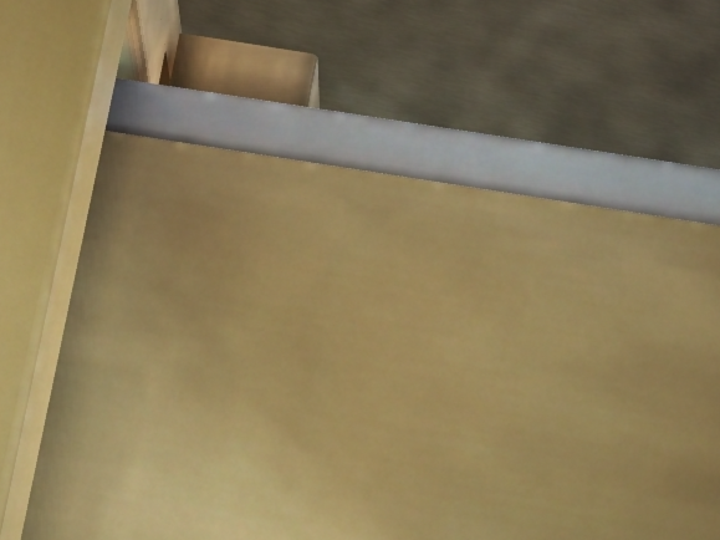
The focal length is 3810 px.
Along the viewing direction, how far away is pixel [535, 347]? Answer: From the look of it, pixel [535, 347] is 464 mm from the camera.
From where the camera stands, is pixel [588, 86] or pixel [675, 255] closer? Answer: Measured from the camera, the closer of pixel [588, 86] and pixel [675, 255] is pixel [675, 255].
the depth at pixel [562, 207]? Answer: Pixel [562, 207] sits 470 mm from the camera.
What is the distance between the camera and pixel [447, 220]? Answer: Pixel [447, 220] lies at roughly 470 mm from the camera.
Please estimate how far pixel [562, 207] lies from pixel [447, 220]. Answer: distance from pixel [562, 207] to pixel [447, 220] is roughly 14 mm
